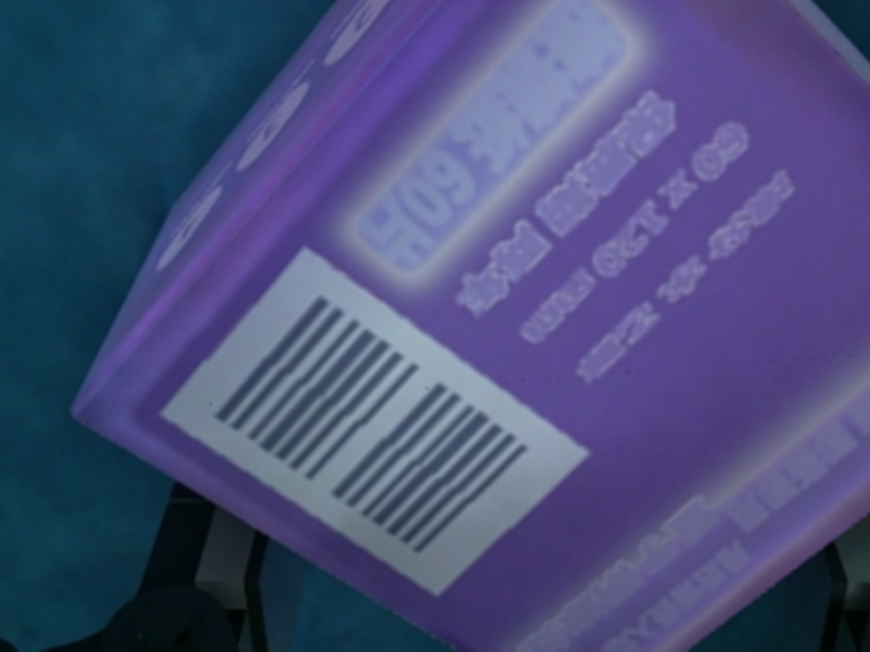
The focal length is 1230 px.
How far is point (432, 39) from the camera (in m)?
0.10
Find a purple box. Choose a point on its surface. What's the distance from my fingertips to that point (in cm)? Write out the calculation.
Where the fingertips would meet: pixel (533, 444), depth ≈ 16.2 cm
Purple box: pixel (441, 265), depth ≈ 10.7 cm
Ahead = object depth − fingertip depth = 10.7 − 16.2 = -5.5 cm
Right of the fingertips ≈ -1.0 cm
Down from the fingertips ≈ -2.4 cm
Straight-line distance = √(ahead² + right² + down²) = √((-5.5)² + (-1.0)² + (-2.4)²) = 6.1 cm
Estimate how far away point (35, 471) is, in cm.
17.2
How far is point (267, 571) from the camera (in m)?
0.13
